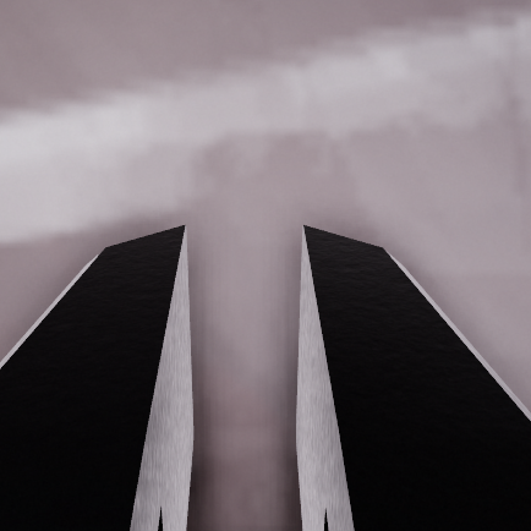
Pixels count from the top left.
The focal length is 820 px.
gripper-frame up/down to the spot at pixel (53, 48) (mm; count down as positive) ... -20
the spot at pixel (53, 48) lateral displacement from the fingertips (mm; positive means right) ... -26
